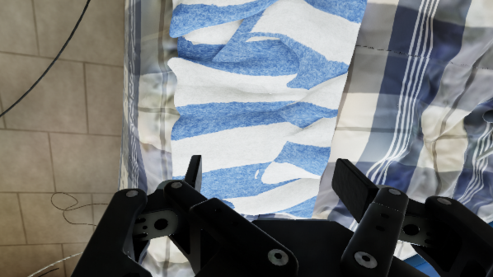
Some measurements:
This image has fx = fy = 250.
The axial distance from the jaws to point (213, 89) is 23 cm.
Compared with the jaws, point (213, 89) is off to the left.
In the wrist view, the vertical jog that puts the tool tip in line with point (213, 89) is 1 cm up.
